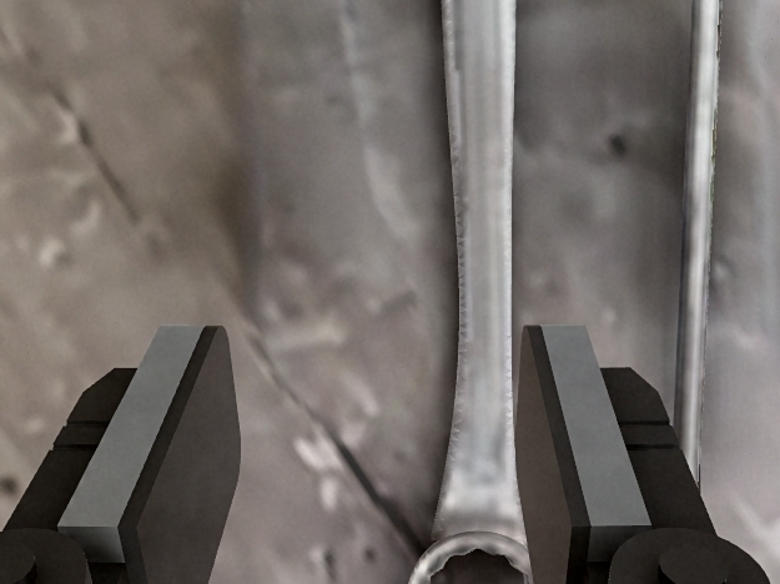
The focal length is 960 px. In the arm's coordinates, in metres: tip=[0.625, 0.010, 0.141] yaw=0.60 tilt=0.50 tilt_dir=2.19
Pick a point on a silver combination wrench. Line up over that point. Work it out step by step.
Silver combination wrench: at (479, 175)
Going straight down, the gripper lands at: (401, 369)
Offset right in the image ≈ 0.016 m
Offset up in the image ≈ 0.040 m
Image right, in the arm's axes = (cos(yaw), sin(yaw)) = (cos(0.60), sin(0.60)) = (0.825, 0.565)
Image up, in the arm's axes = (-sin(yaw), cos(yaw)) = (-0.565, 0.825)
Move = offset right × image right + offset up × image up = 0.016 × (0.825, 0.565) + 0.040 × (-0.565, 0.825) = (-0.009, 0.042) m
Goal = tip + move = (0.625, 0.010) + (-0.009, 0.042) = (0.616, 0.052) m
Distance to move = √((-0.009)² + 0.042²) = 0.043 m
Lined up already (within 0.02 m)? 0.043 ≥ 0.02, so no
